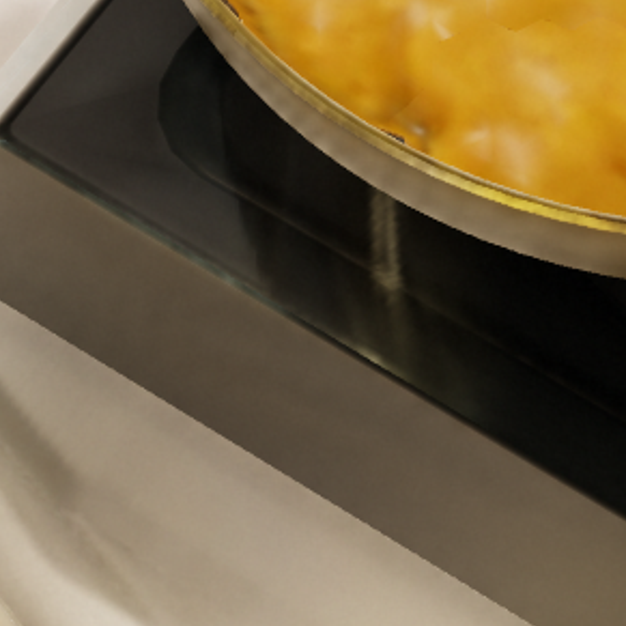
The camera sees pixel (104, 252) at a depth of 108.6 centimeters.
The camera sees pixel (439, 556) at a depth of 110.6 centimeters.
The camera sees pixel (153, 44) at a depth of 108.0 centimeters.
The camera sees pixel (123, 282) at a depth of 109.3 centimeters.
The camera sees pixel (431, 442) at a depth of 105.5 centimeters.
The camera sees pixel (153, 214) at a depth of 106.1 centimeters.
